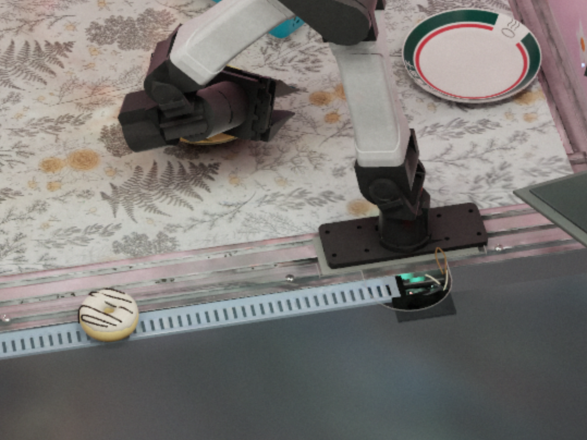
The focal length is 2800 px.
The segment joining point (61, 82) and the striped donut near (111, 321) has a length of 1.5 feet.
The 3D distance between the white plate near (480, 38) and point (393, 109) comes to 1.5 feet.
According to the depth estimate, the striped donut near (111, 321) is 10.7 feet from the camera.
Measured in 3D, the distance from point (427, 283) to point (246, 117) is 1.0 feet.
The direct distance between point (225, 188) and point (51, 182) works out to 0.7 feet.
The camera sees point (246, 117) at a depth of 11.1 feet.
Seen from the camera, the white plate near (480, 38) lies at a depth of 12.0 feet.
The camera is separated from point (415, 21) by 12.1 feet.
